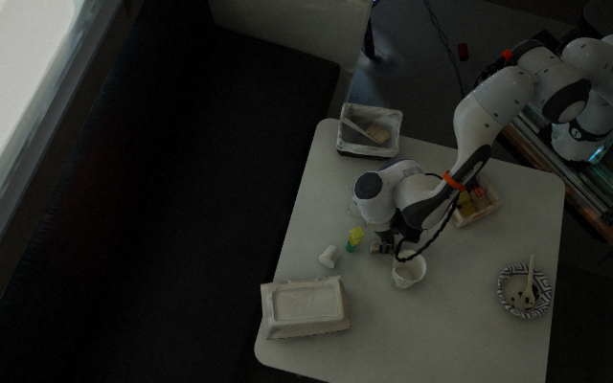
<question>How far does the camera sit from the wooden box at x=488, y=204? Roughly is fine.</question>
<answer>approx. 7 ft</answer>
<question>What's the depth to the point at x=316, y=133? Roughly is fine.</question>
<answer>approx. 7 ft</answer>
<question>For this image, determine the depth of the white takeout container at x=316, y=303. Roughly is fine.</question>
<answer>approx. 6 ft</answer>
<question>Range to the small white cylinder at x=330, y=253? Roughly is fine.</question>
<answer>approx. 6 ft</answer>
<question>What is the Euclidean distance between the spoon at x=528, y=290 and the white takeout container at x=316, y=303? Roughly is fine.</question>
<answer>approx. 2 ft</answer>
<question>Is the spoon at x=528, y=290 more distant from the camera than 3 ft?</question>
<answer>yes</answer>
